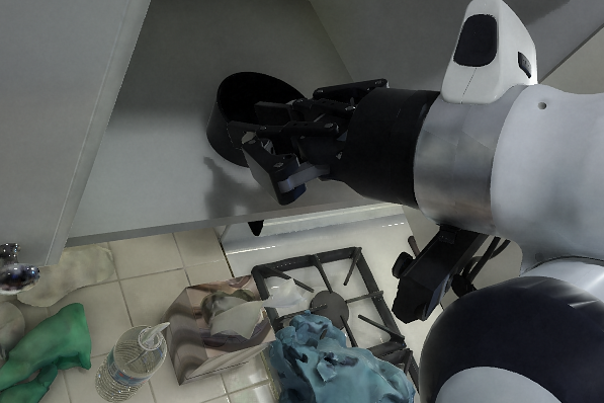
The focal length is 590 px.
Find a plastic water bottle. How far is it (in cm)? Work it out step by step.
Position in the image: (141, 366)
Opposite edges: (112, 348), (148, 379)
Span in the image = √((148 - 112)² + (379 - 348)²) = 48 px
Physical span ≈ 6.2 cm
Depth = focal length × physical span / span in the image = 590 × 6.2 / 48 = 76.2 cm
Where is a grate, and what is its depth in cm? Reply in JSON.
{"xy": [268, 268], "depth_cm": 105.8}
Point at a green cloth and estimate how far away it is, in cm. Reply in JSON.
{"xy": [63, 332], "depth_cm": 80.1}
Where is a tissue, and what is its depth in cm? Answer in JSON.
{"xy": [245, 326], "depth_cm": 76.6}
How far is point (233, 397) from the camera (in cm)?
91.9
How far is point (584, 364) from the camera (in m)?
0.211
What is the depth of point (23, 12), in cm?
21.6
